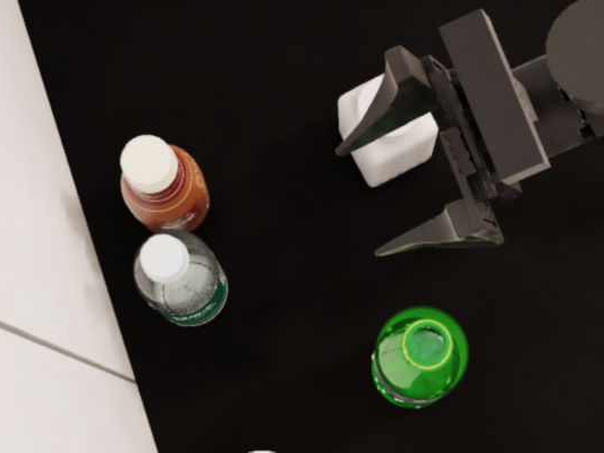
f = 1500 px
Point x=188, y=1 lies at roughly 120.4 centimeters from the camera.
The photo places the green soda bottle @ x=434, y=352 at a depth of 108.7 centimeters.
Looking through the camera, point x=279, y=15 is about 120.0 centimeters away.
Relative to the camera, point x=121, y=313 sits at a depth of 116.5 centimeters.
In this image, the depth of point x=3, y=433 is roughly 63.7 centimeters.
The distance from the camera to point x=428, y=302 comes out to 115.9 centimeters.
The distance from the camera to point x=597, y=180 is 117.1 centimeters.
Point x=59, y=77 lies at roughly 119.7 centimeters from the camera.
